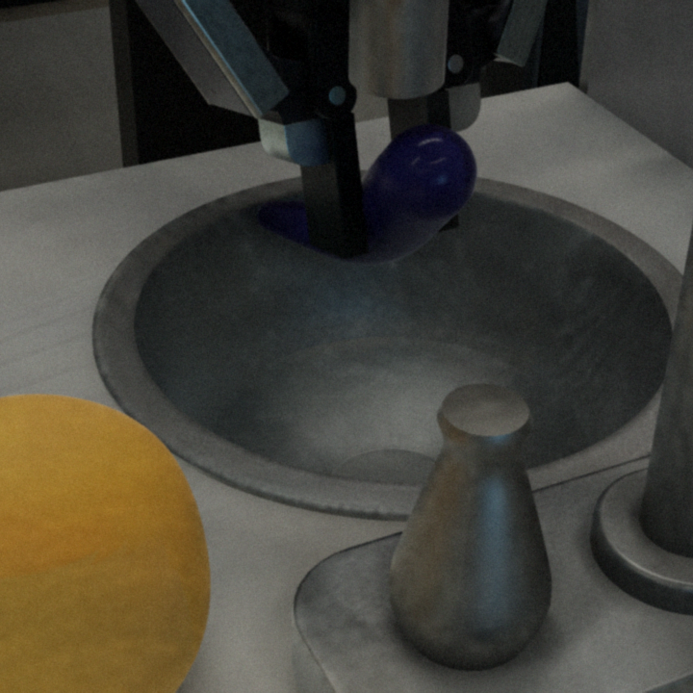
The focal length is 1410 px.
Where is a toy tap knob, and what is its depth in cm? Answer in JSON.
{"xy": [494, 588], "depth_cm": 24.0}
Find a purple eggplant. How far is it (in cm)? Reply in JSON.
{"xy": [394, 196], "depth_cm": 34.4}
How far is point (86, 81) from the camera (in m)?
1.573
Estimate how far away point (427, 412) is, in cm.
43.2
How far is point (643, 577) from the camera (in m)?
0.264
